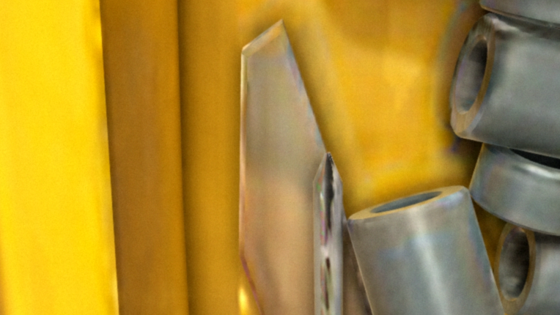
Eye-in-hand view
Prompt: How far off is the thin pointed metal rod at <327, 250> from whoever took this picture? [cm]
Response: About 11.1cm.

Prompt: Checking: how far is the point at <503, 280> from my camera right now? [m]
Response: 0.120m from the camera.

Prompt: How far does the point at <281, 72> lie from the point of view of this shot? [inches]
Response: Around 4.2in.

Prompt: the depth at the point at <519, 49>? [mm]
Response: Estimated at 96mm.

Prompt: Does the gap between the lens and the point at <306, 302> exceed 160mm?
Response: no

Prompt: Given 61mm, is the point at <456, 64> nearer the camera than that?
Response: no

